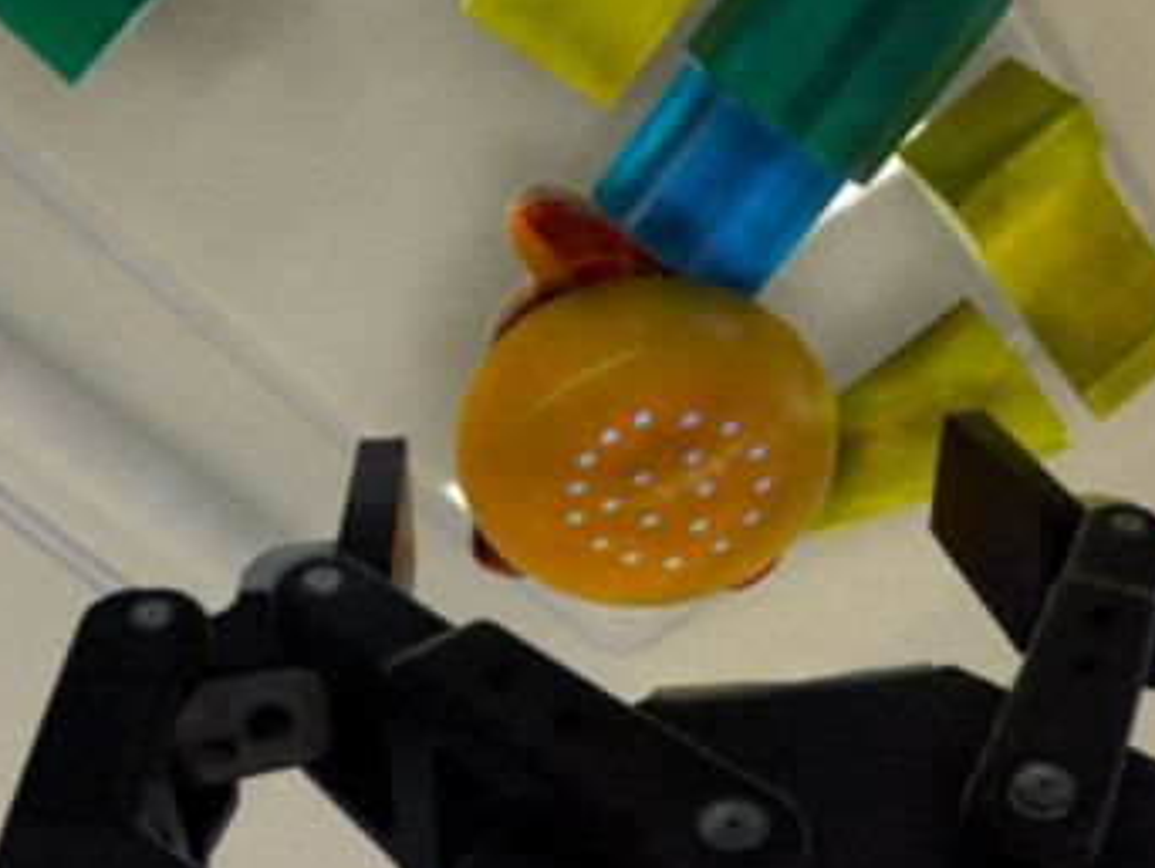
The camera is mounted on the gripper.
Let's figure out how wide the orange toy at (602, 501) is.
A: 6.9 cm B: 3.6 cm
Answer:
A
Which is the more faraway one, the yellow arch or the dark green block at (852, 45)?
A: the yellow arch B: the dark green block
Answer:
A
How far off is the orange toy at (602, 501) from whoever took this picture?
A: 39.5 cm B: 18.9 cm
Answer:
B
